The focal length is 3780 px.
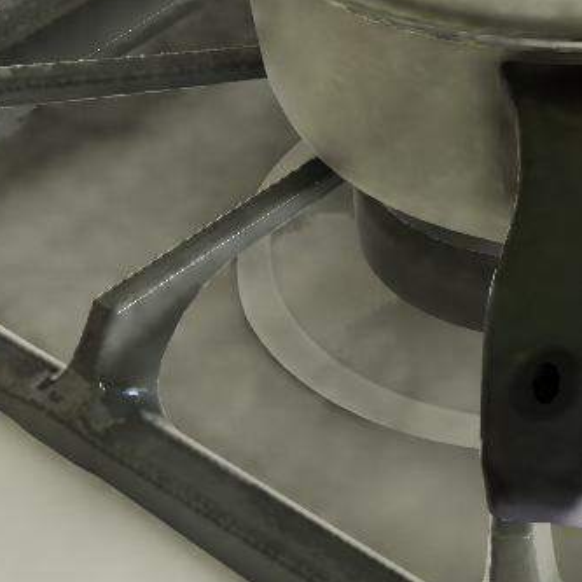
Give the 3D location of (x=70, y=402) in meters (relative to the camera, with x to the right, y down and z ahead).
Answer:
(-0.041, 0.021, 0.710)

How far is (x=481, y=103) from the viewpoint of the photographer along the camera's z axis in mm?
676

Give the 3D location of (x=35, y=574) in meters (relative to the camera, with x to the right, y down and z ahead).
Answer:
(-0.046, 0.051, 0.689)

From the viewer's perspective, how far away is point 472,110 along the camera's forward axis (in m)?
0.679

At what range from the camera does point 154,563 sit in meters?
0.689

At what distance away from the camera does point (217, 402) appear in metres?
0.764

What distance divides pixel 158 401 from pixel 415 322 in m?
0.072

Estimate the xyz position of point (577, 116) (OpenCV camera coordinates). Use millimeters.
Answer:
(50, -30, 652)

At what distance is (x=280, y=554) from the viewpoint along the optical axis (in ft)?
2.219

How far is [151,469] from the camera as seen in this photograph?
69.7 cm

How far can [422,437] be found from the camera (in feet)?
2.470

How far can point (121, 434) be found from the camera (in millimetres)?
706

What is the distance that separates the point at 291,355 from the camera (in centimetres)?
77.3
